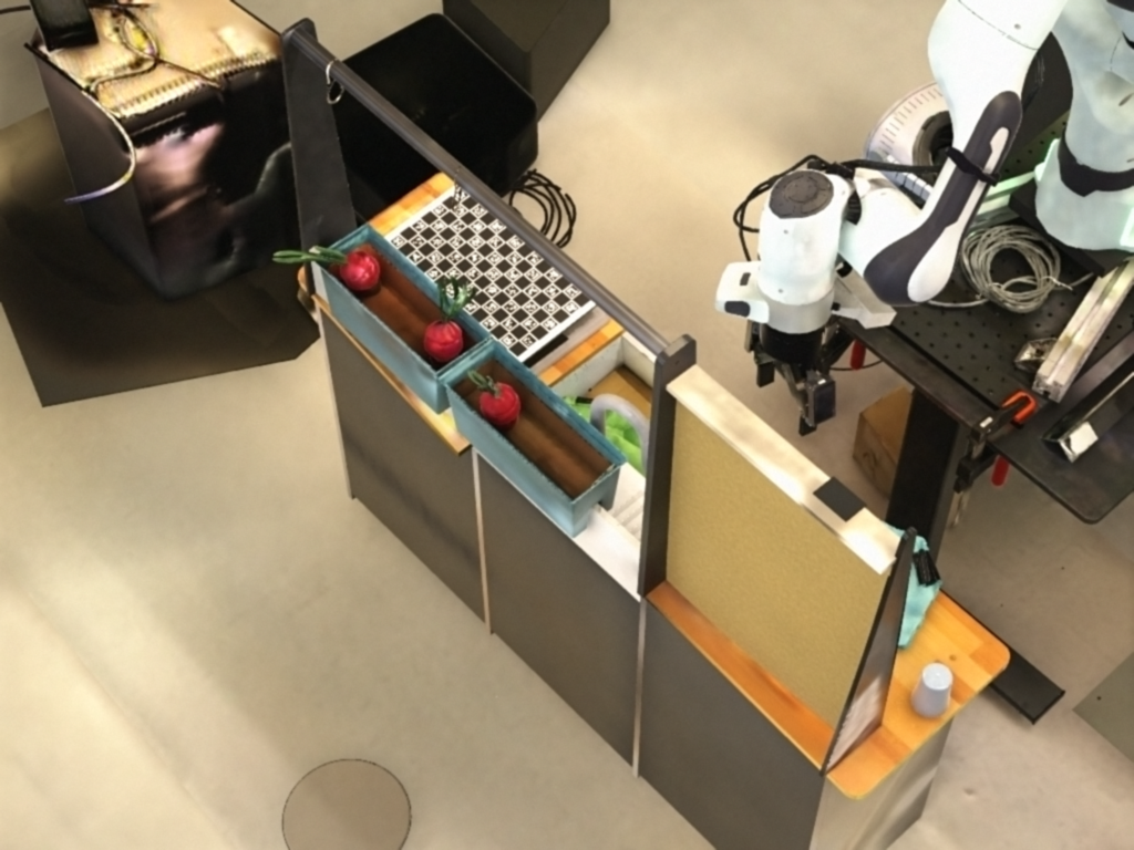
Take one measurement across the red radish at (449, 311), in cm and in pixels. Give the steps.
Physical size ≈ 10.6 cm
Edges: (437, 359), (457, 283)
Size in the image = √((457 − 437)² + (359 − 283)²) = 79 px
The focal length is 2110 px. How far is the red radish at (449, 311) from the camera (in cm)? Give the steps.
Depth = focal length × physical size ÷ size in the image = 2110 × 10.6 ÷ 79 = 283.1 cm
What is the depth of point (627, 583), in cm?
277.4
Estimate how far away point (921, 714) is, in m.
2.65
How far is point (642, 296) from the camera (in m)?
3.74
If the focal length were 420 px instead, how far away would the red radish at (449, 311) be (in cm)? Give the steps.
Depth = focal length × physical size ÷ size in the image = 420 × 10.6 ÷ 79 = 56.4 cm
